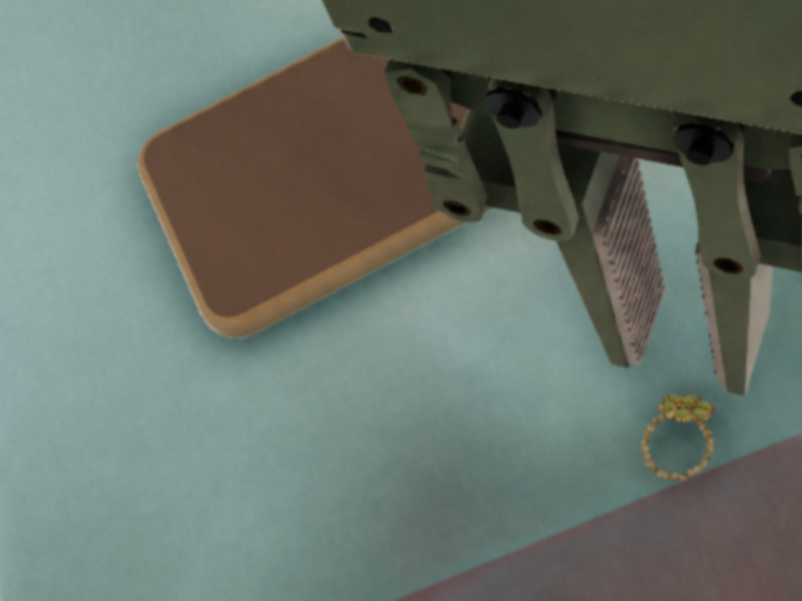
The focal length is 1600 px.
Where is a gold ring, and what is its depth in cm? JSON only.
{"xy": [688, 403], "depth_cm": 41.2}
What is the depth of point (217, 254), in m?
0.458
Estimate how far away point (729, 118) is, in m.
0.257
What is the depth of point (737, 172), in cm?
27.9
